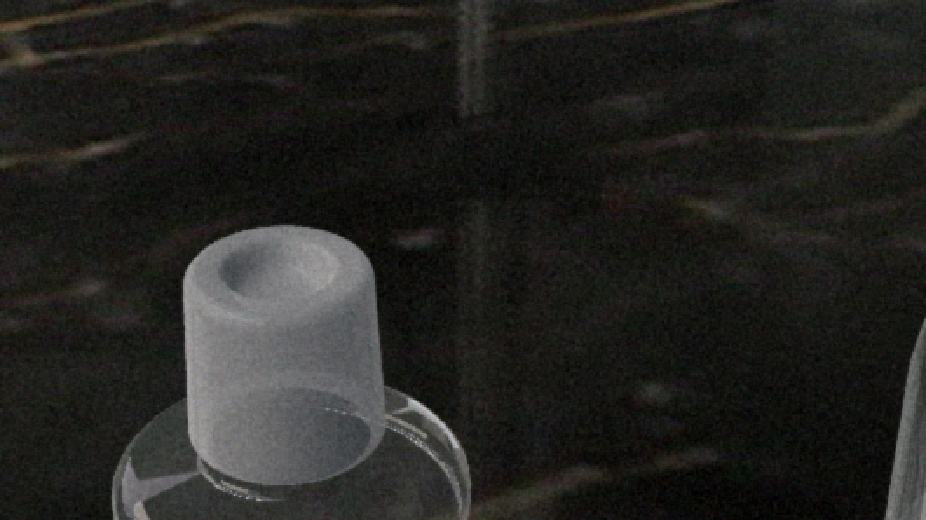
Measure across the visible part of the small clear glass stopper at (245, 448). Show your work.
Physical size: about 3.2 cm
Edges: (113, 514), (383, 380)
Apparent size = sqrt((383 - 113)^2 + (514 - 380)^2) = 301 px
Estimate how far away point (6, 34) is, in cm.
31.9
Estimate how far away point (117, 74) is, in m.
0.306
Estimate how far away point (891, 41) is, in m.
0.307
